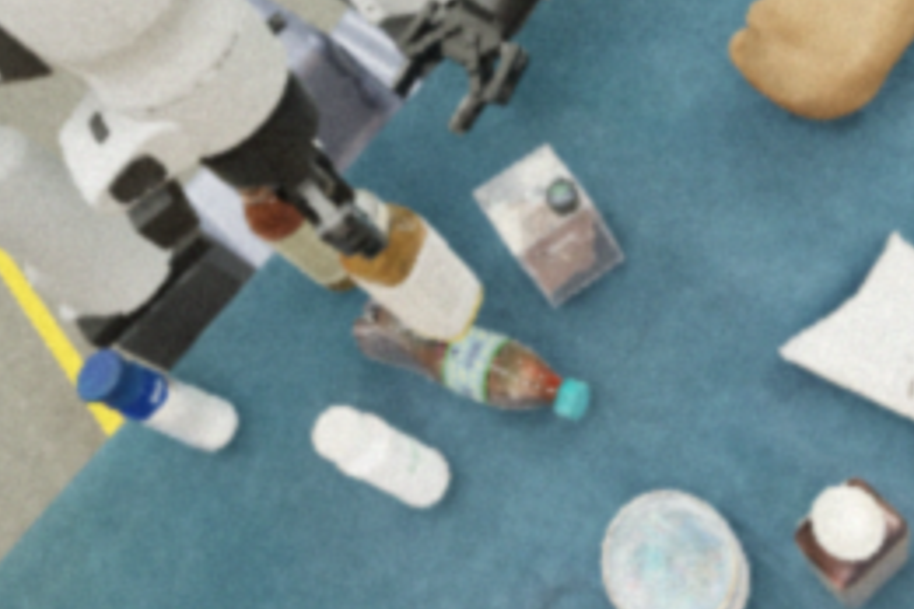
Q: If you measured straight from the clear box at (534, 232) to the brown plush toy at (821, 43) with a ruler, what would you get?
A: 28.8cm
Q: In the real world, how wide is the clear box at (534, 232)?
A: 7.9cm
